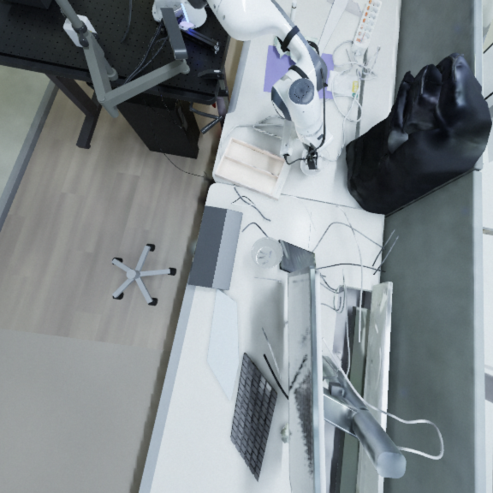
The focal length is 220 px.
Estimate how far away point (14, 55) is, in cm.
89.3
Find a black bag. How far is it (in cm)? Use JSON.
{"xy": [442, 97], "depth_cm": 56.8}
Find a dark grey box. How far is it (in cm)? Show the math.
Pixel: (212, 241)
Endpoints: (208, 287), (223, 208)
Size in pixels = sqrt((223 - 208)^2 + (287 - 208)^2) = 80 px
Real size ≈ 30.3 cm
Depth = focal length * real size / size in pixels = 220 * 30.3 / 80 = 83.3 cm
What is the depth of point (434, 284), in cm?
64.0
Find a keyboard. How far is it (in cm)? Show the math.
Pixel: (261, 399)
Endpoints: (233, 414), (271, 420)
Size in pixels = sqrt((271 - 233)^2 + (420 - 414)^2) = 38 px
Real size ≈ 13.4 cm
Depth = focal length * real size / size in pixels = 220 * 13.4 / 38 = 77.6 cm
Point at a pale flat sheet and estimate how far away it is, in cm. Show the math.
Pixel: (226, 350)
Endpoints: (222, 292), (222, 389)
Size in pixels = 389 - 292 = 97 px
Real size ≈ 33.8 cm
Depth = focal length * real size / size in pixels = 220 * 33.8 / 97 = 76.7 cm
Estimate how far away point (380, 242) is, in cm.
94.1
